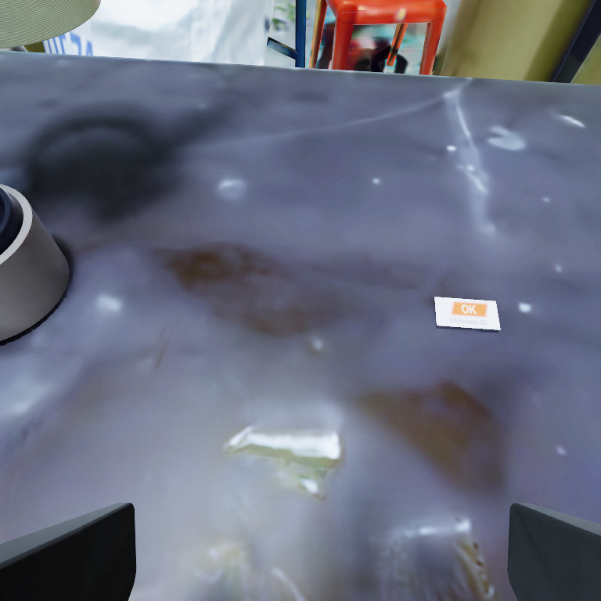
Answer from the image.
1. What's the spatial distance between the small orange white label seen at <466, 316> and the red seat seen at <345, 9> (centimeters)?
152.2
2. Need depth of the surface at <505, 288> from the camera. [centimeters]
25.1
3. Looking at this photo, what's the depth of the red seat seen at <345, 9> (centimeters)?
134.1
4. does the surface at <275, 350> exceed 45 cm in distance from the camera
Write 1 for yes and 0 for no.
0
